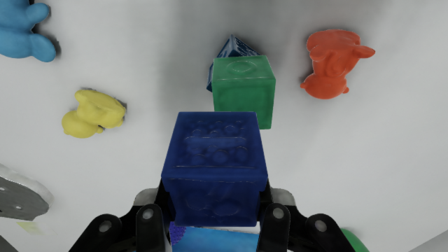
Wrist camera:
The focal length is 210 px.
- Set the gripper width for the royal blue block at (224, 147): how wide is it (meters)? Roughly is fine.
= 0.05
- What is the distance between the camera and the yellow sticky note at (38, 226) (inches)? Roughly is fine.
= 22
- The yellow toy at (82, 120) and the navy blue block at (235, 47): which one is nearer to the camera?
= navy blue block
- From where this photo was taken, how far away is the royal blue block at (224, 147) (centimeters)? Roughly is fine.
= 12
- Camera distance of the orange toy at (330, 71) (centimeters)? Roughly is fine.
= 24
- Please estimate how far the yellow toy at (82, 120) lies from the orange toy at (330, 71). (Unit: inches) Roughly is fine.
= 13
